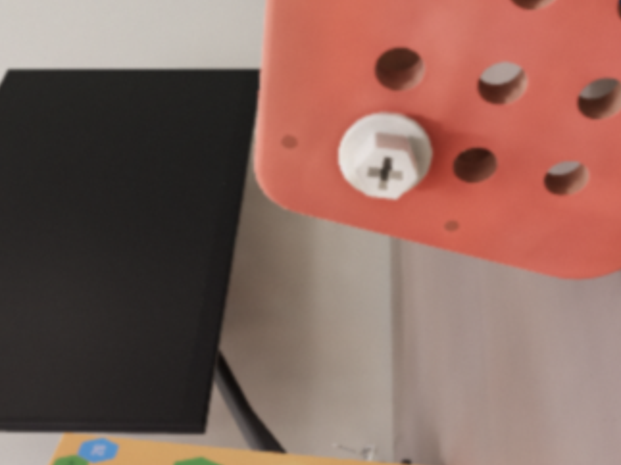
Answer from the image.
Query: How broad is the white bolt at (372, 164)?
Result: Just about 3.3 cm.
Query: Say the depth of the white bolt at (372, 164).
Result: I'd estimate 28.2 cm.
